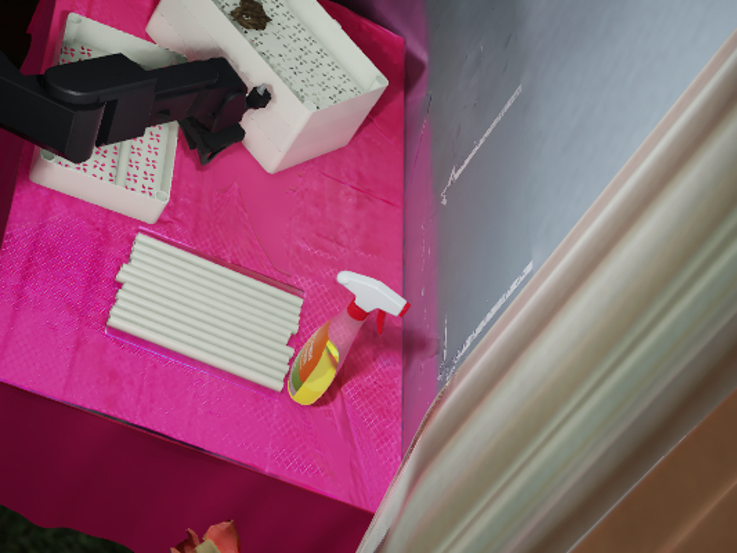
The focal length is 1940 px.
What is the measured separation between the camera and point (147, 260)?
296.8 cm

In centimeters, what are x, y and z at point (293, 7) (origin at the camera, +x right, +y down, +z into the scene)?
(-13.0, -46.9, 338.3)

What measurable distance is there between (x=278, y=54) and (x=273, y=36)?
0.066m

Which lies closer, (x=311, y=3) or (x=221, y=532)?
(x=221, y=532)

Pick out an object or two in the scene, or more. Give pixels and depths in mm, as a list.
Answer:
- white container [331,40]: 3351 mm
- white plastic tube [238,275]: 3035 mm
- spray bottle [371,296]: 2810 mm

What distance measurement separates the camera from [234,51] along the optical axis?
321.3cm

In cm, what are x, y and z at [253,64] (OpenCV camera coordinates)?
(-18.9, -35.0, 319.3)

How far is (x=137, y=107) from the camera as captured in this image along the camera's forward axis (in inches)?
105.95

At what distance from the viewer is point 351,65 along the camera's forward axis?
3.337 meters

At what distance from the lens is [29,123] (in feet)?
8.589

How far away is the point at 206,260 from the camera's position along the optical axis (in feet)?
9.923

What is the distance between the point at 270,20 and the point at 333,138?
0.755 ft

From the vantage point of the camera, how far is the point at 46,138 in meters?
2.618

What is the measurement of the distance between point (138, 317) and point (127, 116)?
0.344 metres

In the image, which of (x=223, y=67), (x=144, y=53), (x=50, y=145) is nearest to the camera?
(x=50, y=145)

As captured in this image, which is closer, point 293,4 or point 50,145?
point 50,145

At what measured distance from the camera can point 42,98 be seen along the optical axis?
2.596 meters

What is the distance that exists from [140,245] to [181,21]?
482 mm
